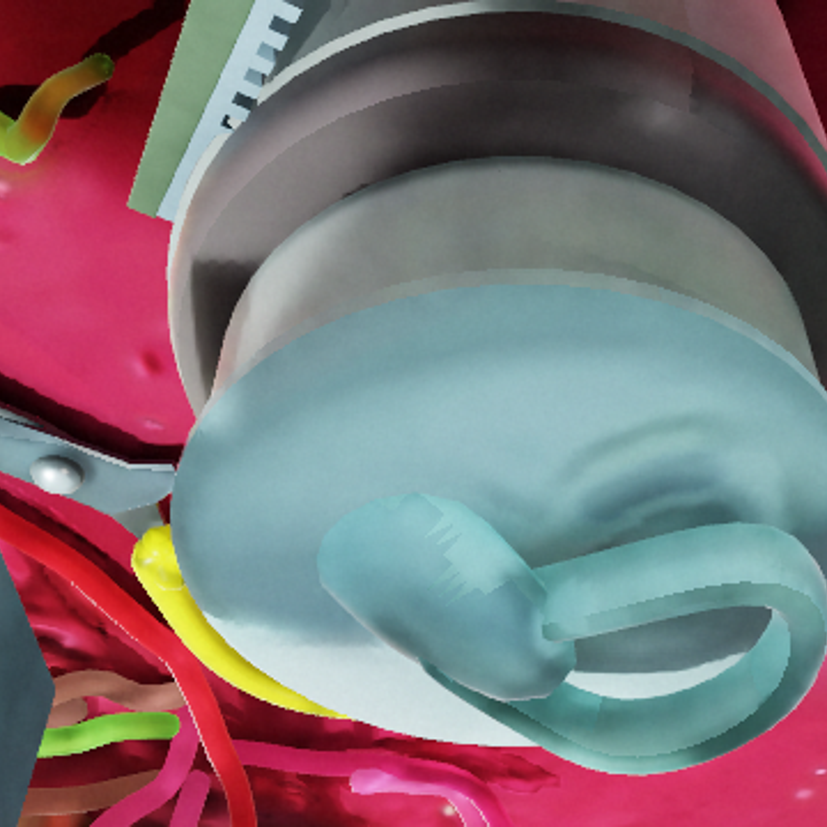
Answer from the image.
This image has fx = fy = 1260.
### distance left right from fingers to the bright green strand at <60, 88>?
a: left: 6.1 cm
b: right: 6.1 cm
a: left: 6.1 cm

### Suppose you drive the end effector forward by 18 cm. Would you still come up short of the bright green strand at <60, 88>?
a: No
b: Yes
a: No

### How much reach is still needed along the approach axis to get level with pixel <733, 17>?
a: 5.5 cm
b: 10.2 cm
a: 5.5 cm

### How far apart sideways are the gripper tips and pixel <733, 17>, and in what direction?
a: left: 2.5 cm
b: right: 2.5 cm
b: right: 2.5 cm

